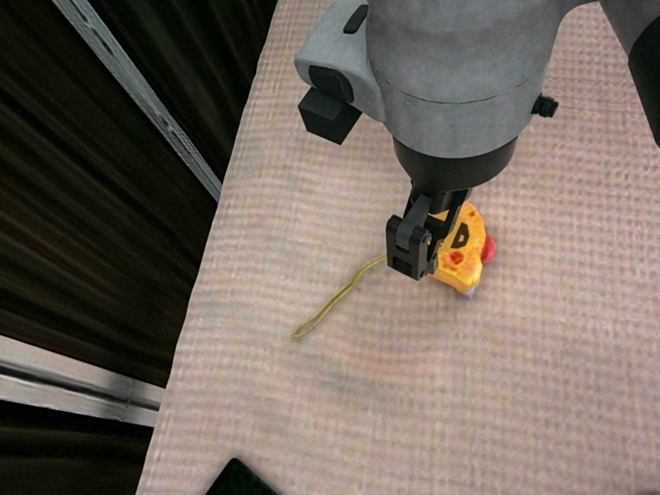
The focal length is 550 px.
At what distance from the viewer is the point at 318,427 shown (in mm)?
450

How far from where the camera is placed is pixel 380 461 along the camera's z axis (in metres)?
0.431

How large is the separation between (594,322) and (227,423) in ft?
1.036

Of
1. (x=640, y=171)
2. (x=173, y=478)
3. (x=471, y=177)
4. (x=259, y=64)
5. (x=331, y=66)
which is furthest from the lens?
(x=259, y=64)

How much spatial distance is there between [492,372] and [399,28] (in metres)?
0.313

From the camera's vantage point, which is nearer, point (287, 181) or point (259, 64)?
point (287, 181)

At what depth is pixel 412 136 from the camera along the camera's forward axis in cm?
27.8

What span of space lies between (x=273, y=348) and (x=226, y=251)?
110 millimetres

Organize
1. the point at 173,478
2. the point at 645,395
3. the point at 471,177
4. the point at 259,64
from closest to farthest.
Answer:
the point at 471,177 < the point at 645,395 < the point at 173,478 < the point at 259,64

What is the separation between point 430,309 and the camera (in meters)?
0.472

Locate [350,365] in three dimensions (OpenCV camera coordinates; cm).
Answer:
(1.7, 10.0, 46.5)

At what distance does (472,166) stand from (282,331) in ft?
0.827

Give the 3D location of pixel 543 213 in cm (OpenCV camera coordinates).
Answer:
(19.2, -3.0, 48.9)

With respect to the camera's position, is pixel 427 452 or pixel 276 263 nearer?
pixel 427 452

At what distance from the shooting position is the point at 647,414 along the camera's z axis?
0.412m

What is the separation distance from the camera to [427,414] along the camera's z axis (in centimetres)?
43.9

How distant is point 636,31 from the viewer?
0.181 meters

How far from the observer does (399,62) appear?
23.8cm

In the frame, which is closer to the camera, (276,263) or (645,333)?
(645,333)

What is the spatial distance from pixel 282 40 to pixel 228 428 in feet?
1.391

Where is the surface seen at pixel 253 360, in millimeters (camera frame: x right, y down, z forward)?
(-67, 100, 482)

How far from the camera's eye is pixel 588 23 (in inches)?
22.10

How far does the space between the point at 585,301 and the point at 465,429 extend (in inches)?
5.75
